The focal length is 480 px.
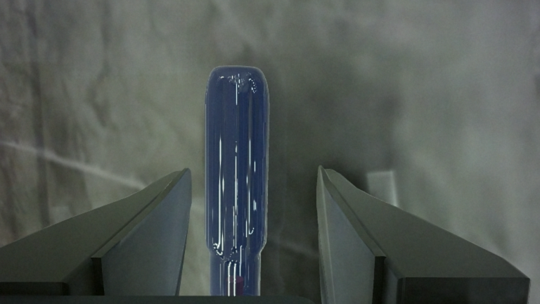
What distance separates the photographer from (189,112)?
16.5 centimetres

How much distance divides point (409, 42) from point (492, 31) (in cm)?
2.2

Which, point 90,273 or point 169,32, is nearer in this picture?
point 90,273

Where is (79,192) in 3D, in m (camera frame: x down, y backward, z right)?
(0.016, -0.187, -0.074)

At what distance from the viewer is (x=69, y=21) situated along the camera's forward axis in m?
0.176

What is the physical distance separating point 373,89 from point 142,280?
8.5cm

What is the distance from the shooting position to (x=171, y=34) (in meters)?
0.163

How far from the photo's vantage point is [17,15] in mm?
183

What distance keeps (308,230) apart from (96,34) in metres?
0.102

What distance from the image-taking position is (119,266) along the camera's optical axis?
0.297ft

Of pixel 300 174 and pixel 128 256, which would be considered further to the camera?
pixel 300 174

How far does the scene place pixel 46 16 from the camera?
0.179 meters

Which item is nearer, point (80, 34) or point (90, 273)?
point (90, 273)

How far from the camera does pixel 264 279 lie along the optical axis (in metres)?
0.166

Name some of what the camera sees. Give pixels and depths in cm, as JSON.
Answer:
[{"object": "blue screwdriver", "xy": [238, 119], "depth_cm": 13.9}]

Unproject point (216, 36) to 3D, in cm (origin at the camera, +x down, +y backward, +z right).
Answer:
(-3.8, -15.8, -1.8)

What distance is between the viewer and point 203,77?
0.161 meters

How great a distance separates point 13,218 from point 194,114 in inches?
3.82
